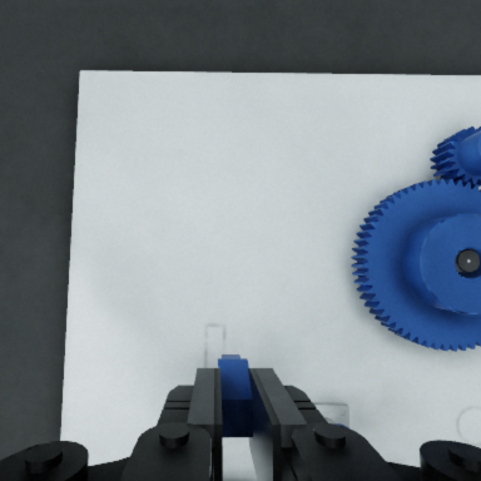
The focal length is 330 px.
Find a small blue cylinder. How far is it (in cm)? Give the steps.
Location: (471, 157)
Edge pixels: (473, 127), (479, 186)
Span in the image = sqrt((479 - 473)^2 + (186 - 127)^2) = 59 px
Actual span: about 2.2 cm
Distance = focal length * actual span / span in the image = 330 * 2.2 / 59 = 12.3 cm
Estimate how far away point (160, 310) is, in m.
0.130
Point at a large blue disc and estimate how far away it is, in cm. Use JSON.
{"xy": [440, 298], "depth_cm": 10.9}
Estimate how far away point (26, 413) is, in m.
0.134
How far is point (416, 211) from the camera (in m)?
0.121
